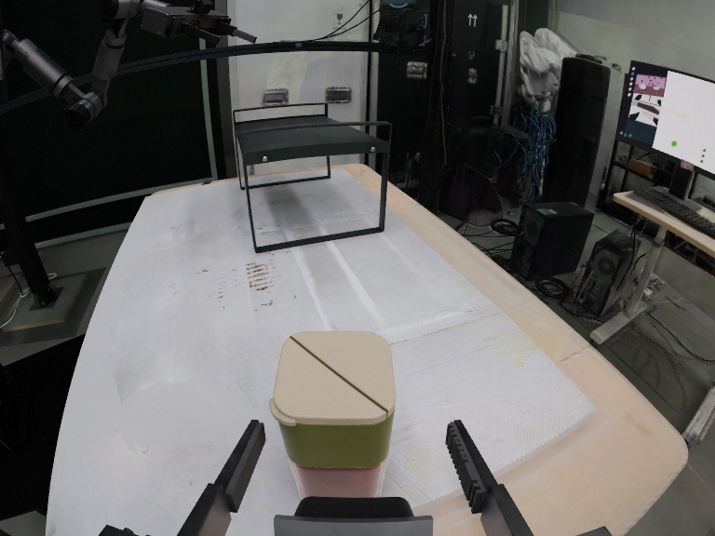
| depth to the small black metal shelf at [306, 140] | 51.4 centimetres |
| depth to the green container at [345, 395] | 15.9 centimetres |
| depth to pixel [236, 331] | 37.4 centimetres |
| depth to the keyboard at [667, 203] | 89.0 centimetres |
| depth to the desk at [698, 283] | 96.5 centimetres |
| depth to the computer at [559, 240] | 156.3 centimetres |
